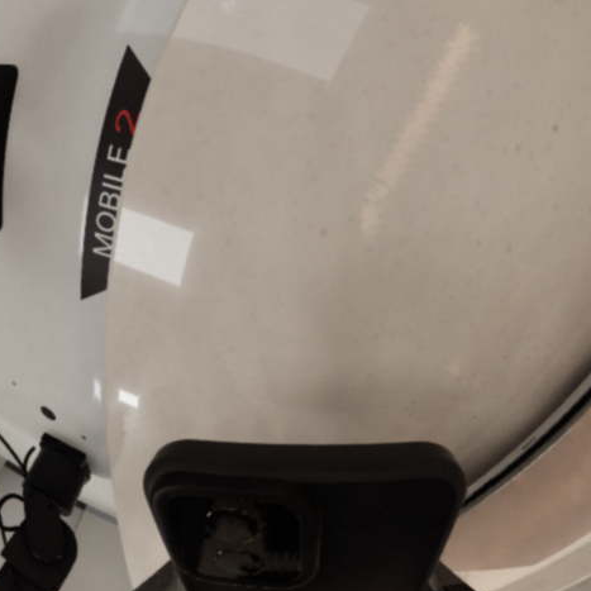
Operator: Of the surface at (567,182) and the black phone @ (304,514), which is a longer way from the camera?
Robot: The surface at (567,182).
Operator: Judge whether the surface at (572,199) lies more than 5 centimetres away from the camera. Answer yes or no.
Robot: Yes.
Operator: What's the depth of the surface at (439,315) in this frame, in cm? No need to be exact.
Robot: Around 11 centimetres.
